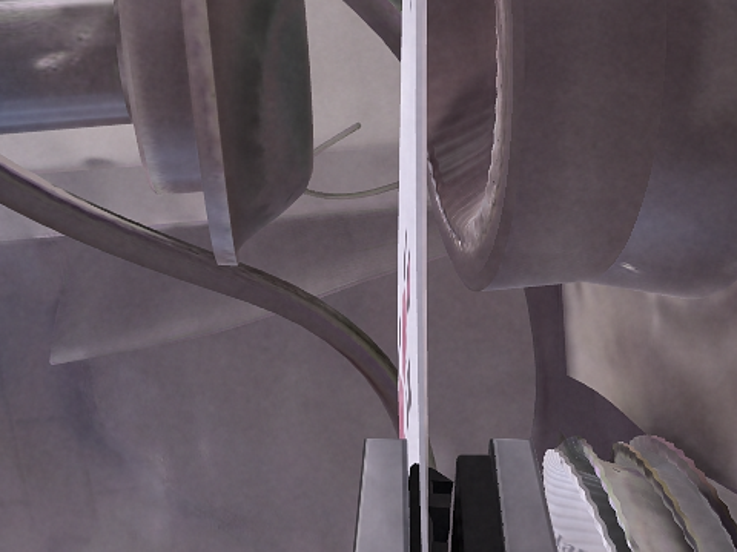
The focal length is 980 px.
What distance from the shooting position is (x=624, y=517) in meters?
0.358

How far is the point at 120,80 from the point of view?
342mm

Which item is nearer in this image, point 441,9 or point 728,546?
point 728,546

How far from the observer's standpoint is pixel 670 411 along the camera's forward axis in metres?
0.419

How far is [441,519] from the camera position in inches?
3.22

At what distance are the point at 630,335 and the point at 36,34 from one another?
285 millimetres

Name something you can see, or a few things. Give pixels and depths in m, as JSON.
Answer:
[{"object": "white paper disc", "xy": [419, 97], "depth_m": 0.062}]

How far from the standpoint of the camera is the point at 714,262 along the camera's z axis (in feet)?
1.114

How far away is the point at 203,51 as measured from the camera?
28.8cm

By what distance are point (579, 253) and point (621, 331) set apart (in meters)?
0.141

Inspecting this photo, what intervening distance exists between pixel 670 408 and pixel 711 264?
0.100 meters

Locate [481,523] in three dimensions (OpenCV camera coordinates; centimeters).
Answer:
(0.9, 2.1, 8.1)

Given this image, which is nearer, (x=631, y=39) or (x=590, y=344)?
(x=631, y=39)

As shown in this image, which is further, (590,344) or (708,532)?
(590,344)

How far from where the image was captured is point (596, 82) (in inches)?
11.43

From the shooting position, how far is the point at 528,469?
85 mm

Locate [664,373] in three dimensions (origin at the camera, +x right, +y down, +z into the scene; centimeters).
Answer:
(12.8, 4.2, 42.1)

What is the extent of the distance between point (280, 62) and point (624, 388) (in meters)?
0.251
